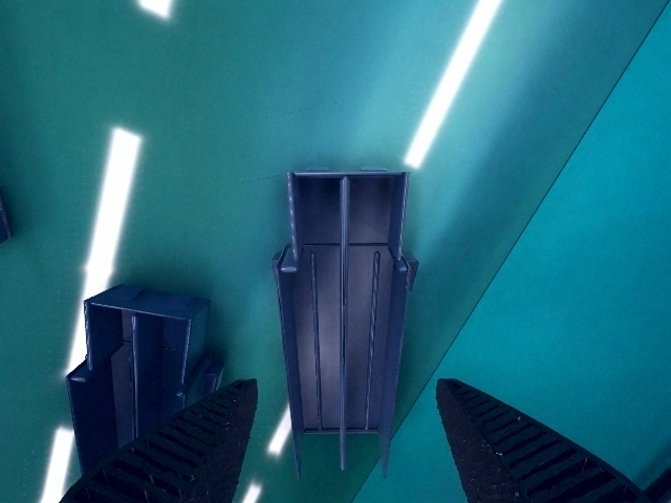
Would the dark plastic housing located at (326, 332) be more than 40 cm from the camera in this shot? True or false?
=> False.
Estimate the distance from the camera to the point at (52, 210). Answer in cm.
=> Around 13.5 cm.
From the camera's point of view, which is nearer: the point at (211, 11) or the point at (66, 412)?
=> That would be the point at (211, 11).
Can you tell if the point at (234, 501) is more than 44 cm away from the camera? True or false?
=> False.
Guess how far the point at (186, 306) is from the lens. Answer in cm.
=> About 13.3 cm.
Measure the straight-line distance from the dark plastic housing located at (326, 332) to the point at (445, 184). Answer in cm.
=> Best guess: 8.0 cm.
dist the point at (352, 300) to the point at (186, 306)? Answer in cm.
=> About 6.7 cm apart.
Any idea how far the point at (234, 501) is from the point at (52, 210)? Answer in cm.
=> My estimate is 17.8 cm.
